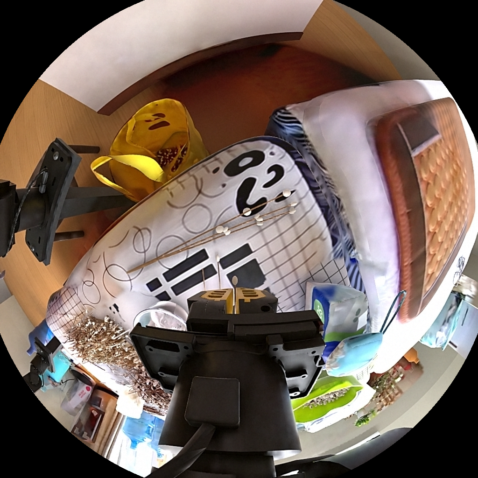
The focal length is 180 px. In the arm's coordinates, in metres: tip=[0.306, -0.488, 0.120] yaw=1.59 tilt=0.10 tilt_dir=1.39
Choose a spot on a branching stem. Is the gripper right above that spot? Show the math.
Branching stem: pixel (287, 192)
Where the gripper would land: (231, 271)
Error right in the picture ≈ 0.062 m
Error up in the picture ≈ 0.100 m
Picture right, in the arm's axes = (cos(yaw), sin(yaw)) = (cos(1.59), sin(1.59)) = (-0.019, 1.000)
Picture up, in the arm's axes = (-sin(yaw), cos(yaw)) = (-1.000, -0.019)
Move = error right · picture right + error up · picture up = 0.062 · (-0.019, 1.000) + 0.100 · (-1.000, -0.019) = (-0.101, 0.060) m
Goal = tip + move = (0.306, -0.488) + (-0.101, 0.060) = (0.205, -0.428) m
Distance to move = √((-0.101)² + 0.060²) = 0.117 m
Lined up (within 0.02 m)? 0.117 ≥ 0.02, so no
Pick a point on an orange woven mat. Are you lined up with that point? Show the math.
Orange woven mat: pixel (421, 202)
Where the gripper would land: (231, 271)
Error right in the picture ≈ 0.340 m
Error up in the picture ≈ 0.112 m
Picture right, in the arm's axes = (cos(yaw), sin(yaw)) = (cos(1.59), sin(1.59)) = (-0.019, 1.000)
Picture up, in the arm's axes = (-sin(yaw), cos(yaw)) = (-1.000, -0.019)
Move = error right · picture right + error up · picture up = 0.340 · (-0.019, 1.000) + 0.112 · (-1.000, -0.019) = (-0.118, 0.338) m
Goal = tip + move = (0.306, -0.488) + (-0.118, 0.338) = (0.188, -0.150) m
Distance to move = √((-0.118)² + 0.338²) = 0.358 m
Lined up (within 0.02 m)? 0.358 ≥ 0.02, so no
